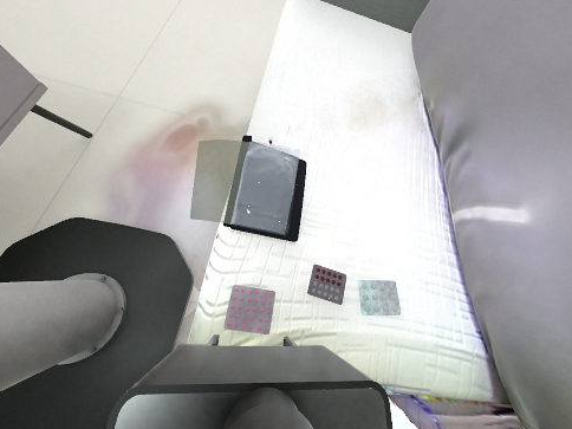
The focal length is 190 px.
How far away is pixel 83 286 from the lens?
44.7 centimetres

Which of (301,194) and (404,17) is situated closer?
(301,194)

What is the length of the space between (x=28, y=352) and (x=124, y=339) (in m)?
0.24

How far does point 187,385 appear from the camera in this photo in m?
0.10

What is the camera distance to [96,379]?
476mm

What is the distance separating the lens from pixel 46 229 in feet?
1.77

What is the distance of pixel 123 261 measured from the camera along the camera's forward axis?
559mm

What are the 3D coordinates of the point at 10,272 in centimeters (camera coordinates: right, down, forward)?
(-74.8, 15.7, 49.5)

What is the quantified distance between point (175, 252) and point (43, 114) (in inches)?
21.24

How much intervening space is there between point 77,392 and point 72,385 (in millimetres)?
21

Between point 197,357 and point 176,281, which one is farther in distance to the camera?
point 176,281

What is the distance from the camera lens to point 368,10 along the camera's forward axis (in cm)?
62.2

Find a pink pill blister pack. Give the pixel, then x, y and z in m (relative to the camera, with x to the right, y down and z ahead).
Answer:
[249,306], at (-0.058, 0.144, 0.301)

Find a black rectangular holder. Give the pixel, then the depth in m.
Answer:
(261, 174), 0.313 m

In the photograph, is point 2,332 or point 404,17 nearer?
point 2,332

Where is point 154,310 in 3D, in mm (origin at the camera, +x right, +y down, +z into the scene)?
(-381, 275, 543)

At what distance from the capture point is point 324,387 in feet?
0.37

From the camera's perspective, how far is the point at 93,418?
0.46 meters

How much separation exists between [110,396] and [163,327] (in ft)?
0.57
